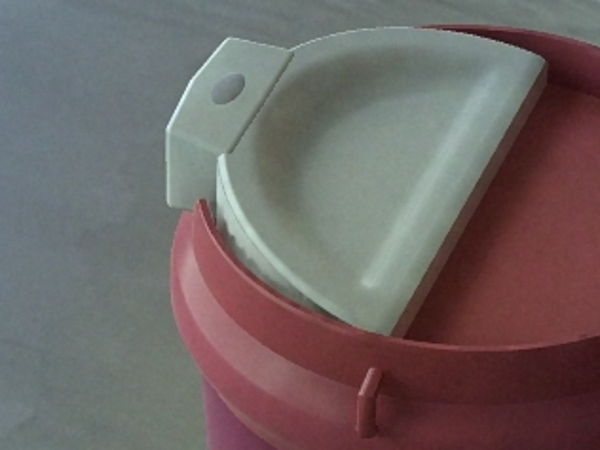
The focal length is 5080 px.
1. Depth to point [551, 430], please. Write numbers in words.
Seventy-two centimetres
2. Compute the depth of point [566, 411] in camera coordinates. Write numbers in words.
Seventy-two centimetres
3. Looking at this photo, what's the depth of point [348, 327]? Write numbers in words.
Seventy-one centimetres
